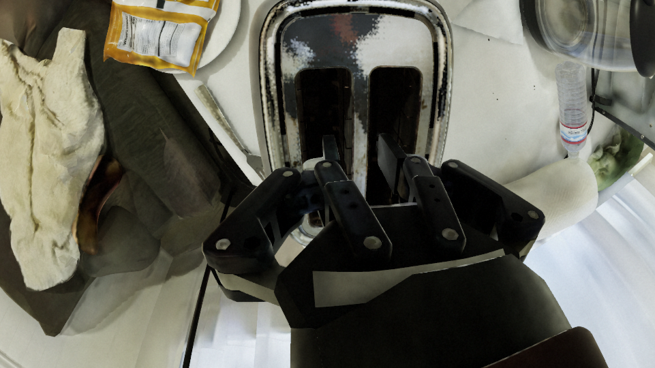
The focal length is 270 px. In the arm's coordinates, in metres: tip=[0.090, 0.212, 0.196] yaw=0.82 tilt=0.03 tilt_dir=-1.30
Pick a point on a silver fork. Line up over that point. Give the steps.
Silver fork: at (255, 164)
Spot straight below the gripper: (334, 88)
Offset right in the image: about -0.117 m
Offset up in the image: about -0.122 m
Image right, in the arm's axes = (cos(yaw), sin(yaw)) = (cos(0.82), sin(0.82)) = (0.682, 0.731)
Image up, in the arm's axes = (-sin(yaw), cos(yaw)) = (-0.731, 0.682)
Move = offset right * image right + offset up * image up = -0.117 * (0.682, 0.731) + (-0.122) * (-0.731, 0.682) = (0.009, -0.169) m
Target = tip + move = (0.090, 0.212) + (0.009, -0.169) = (0.099, 0.043) m
Distance to move = sqrt(0.009^2 + (-0.169)^2) = 0.169 m
Lined up before the move (within 0.02 m)? 0.169 >= 0.02, so no
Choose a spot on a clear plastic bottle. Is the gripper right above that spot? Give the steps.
Clear plastic bottle: at (576, 93)
Spot straight below the gripper: (334, 88)
Offset right in the image: about 0.404 m
Offset up in the image: about 0.029 m
Image right, in the arm's axes = (cos(yaw), sin(yaw)) = (cos(0.82), sin(0.82)) = (0.682, 0.731)
Image up, in the arm's axes = (-sin(yaw), cos(yaw)) = (-0.731, 0.682)
Move = offset right * image right + offset up * image up = 0.404 * (0.682, 0.731) + 0.029 * (-0.731, 0.682) = (0.254, 0.315) m
Target = tip + move = (0.090, 0.212) + (0.254, 0.315) = (0.344, 0.527) m
Distance to move = sqrt(0.254^2 + 0.315^2) = 0.405 m
Lined up (within 0.02 m)? 0.405 >= 0.02, so no
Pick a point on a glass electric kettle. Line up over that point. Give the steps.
Glass electric kettle: at (567, 24)
Spot straight below the gripper: (334, 88)
Offset right in the image: about 0.284 m
Offset up in the image: about 0.123 m
Image right, in the arm's axes = (cos(yaw), sin(yaw)) = (cos(0.82), sin(0.82)) = (0.682, 0.731)
Image up, in the arm's axes = (-sin(yaw), cos(yaw)) = (-0.731, 0.682)
Move = offset right * image right + offset up * image up = 0.284 * (0.682, 0.731) + 0.123 * (-0.731, 0.682) = (0.104, 0.291) m
Target = tip + move = (0.090, 0.212) + (0.104, 0.291) = (0.194, 0.503) m
Distance to move = sqrt(0.104^2 + 0.291^2) = 0.309 m
Lined up before the move (within 0.02 m)? 0.309 >= 0.02, so no
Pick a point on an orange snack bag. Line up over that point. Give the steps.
Orange snack bag: at (168, 35)
Spot straight below the gripper: (334, 88)
Offset right in the image: about -0.196 m
Offset up in the image: about 0.088 m
Image right, in the arm's axes = (cos(yaw), sin(yaw)) = (cos(0.82), sin(0.82)) = (0.682, 0.731)
Image up, in the arm's axes = (-sin(yaw), cos(yaw)) = (-0.731, 0.682)
Move = offset right * image right + offset up * image up = -0.196 * (0.682, 0.731) + 0.088 * (-0.731, 0.682) = (-0.198, -0.083) m
Target = tip + move = (0.090, 0.212) + (-0.198, -0.083) = (-0.108, 0.129) m
Distance to move = sqrt((-0.198)^2 + (-0.083)^2) = 0.215 m
Lined up before the move (within 0.02 m)? 0.215 >= 0.02, so no
